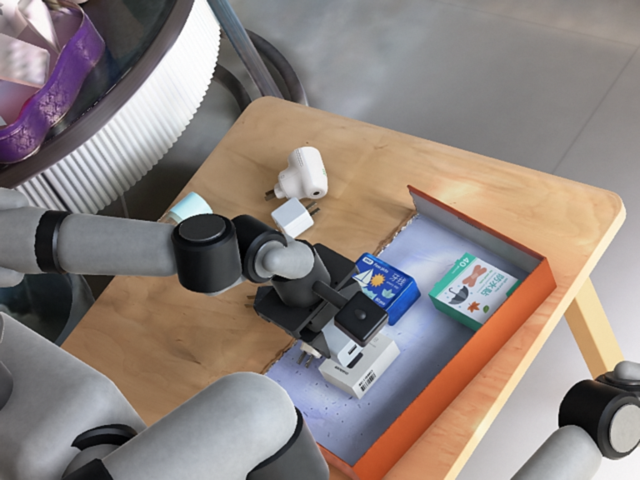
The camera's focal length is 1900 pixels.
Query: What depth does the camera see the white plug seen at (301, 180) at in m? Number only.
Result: 2.30
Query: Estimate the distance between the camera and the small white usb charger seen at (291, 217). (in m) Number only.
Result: 2.29
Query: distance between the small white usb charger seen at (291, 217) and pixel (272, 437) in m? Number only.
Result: 0.85
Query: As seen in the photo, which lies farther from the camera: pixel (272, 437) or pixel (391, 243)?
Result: pixel (391, 243)
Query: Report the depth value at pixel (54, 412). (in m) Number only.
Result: 1.50
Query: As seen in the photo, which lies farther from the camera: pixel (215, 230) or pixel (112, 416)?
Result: pixel (215, 230)
